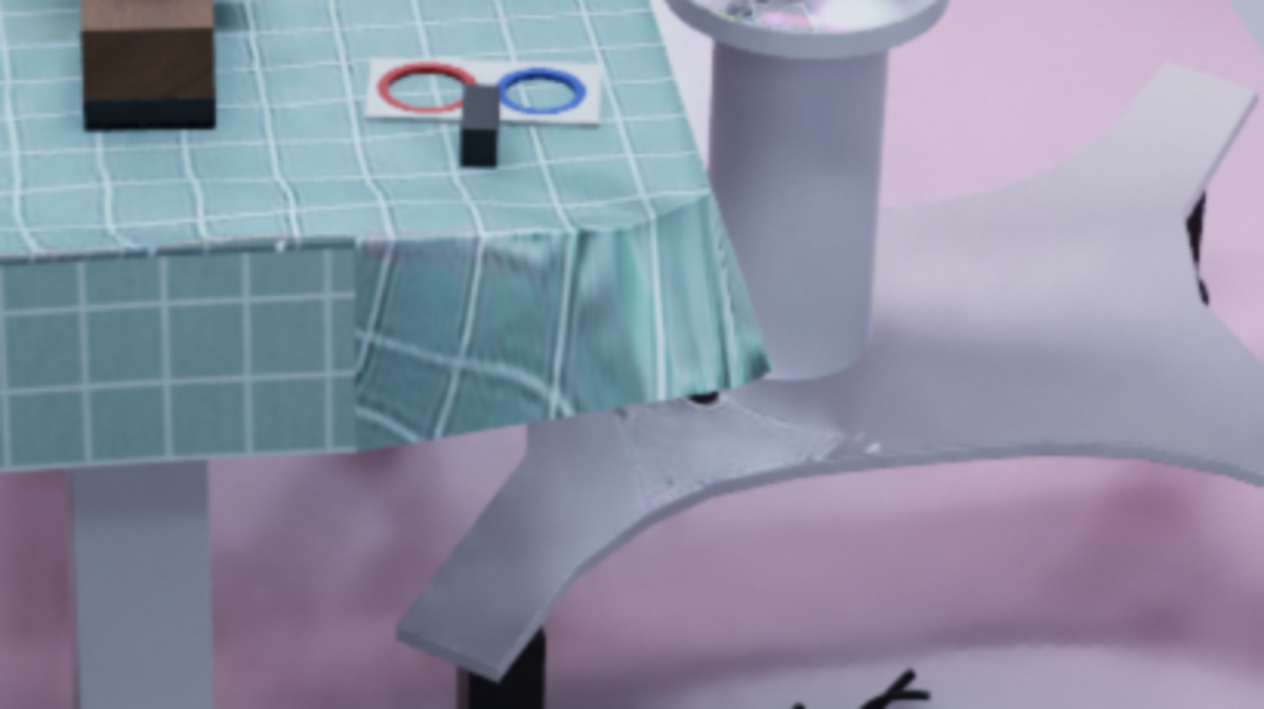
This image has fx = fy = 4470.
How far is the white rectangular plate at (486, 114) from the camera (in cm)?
243.6
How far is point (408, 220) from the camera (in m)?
2.353
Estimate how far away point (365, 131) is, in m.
2.433
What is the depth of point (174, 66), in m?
2.416
